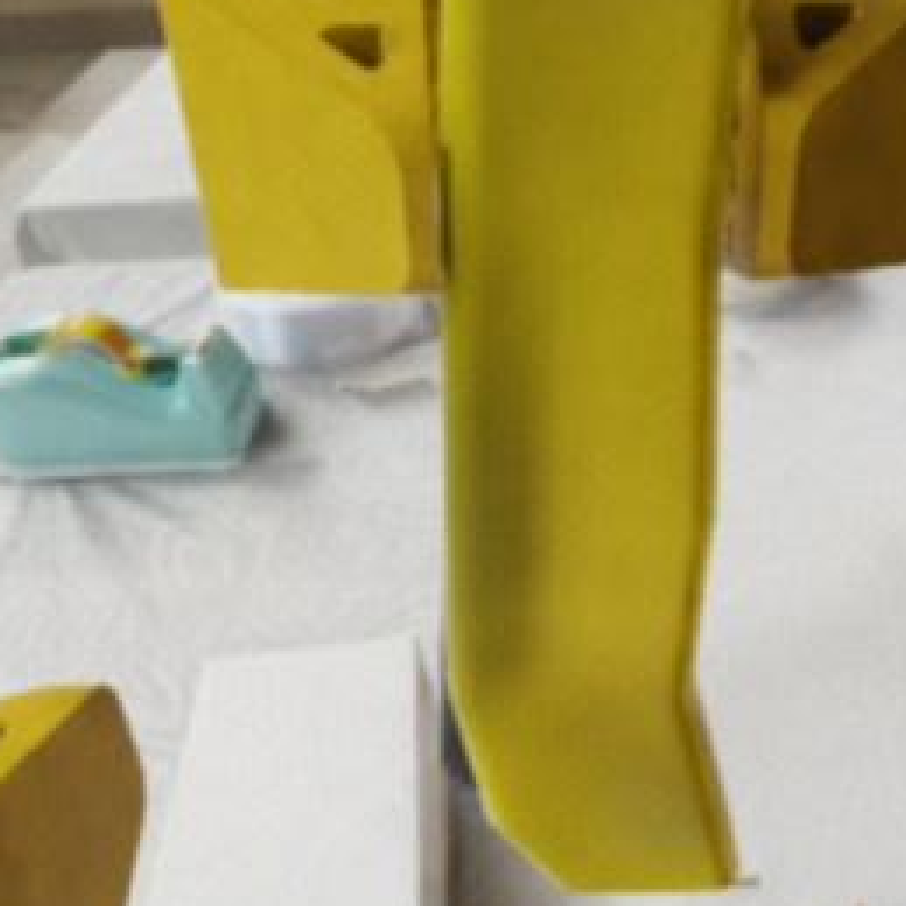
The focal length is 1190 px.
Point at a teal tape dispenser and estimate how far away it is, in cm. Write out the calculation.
Pixel: (57, 407)
Endpoints: (112, 318), (117, 461)
Size in the image = √((117 - 112)² + (461 - 318)²) = 143 px
Actual size ≈ 5.7 cm
Distance = focal length × actual size / size in the image = 1190 × 5.7 / 143 = 47.4 cm
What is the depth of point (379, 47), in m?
0.103
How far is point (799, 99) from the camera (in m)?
0.095
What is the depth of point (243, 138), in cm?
11.0
